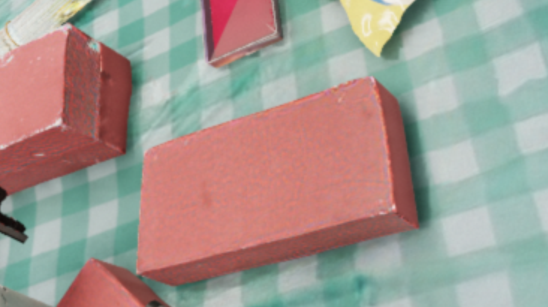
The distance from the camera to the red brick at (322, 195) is 53.6 centimeters.
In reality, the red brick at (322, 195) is 12.4 centimeters wide.
